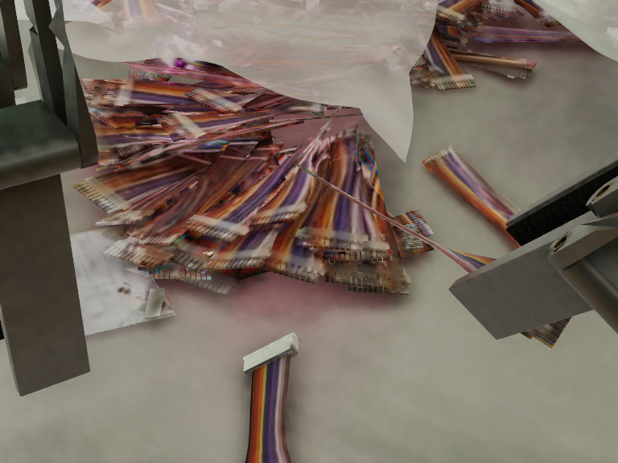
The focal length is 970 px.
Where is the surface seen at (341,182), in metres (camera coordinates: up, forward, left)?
(0.022, 0.430, -0.014)

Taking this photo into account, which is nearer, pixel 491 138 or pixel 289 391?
pixel 289 391

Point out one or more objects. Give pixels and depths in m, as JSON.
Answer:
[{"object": "multicoloured wire strip", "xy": [469, 265], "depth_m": 0.303}, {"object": "white plastic cap", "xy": [289, 346], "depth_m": 0.340}]

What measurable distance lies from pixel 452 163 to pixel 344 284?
11.4 centimetres

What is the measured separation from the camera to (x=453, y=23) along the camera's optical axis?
23.51 inches

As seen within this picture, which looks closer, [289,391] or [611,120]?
[289,391]

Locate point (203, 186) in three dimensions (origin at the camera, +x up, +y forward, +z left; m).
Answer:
(0.020, 0.433, 0.047)

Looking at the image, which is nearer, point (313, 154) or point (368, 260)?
point (368, 260)

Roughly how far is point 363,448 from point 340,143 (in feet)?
0.586

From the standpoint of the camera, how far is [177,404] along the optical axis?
0.336 m

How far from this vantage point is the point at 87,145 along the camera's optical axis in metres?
0.233

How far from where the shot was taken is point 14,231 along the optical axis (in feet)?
0.842

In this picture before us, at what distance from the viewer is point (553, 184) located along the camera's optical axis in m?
0.486

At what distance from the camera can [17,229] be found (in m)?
0.257

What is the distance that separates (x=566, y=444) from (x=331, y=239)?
0.122 meters

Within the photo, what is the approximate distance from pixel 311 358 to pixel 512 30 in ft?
1.174

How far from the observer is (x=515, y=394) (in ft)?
1.157

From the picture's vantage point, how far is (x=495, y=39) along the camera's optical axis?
0.627 m
